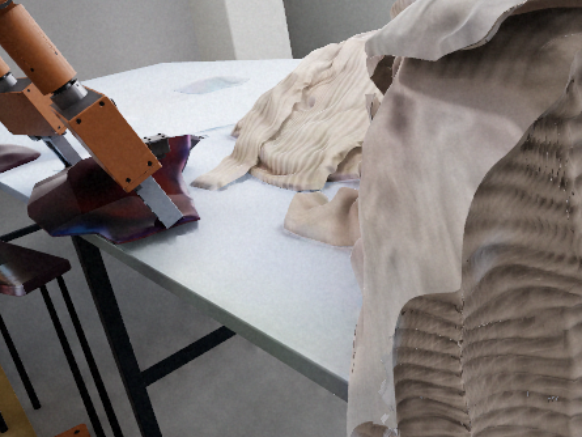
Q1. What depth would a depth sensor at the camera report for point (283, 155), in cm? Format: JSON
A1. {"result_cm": 80}

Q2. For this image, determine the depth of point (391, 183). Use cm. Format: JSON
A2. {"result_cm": 29}

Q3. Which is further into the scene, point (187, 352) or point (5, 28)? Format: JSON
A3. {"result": "point (187, 352)"}

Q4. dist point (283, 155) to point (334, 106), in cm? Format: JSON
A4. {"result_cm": 13}

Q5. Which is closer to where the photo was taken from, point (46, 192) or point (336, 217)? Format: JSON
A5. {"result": "point (336, 217)"}

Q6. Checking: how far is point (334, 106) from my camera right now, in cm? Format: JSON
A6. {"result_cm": 86}

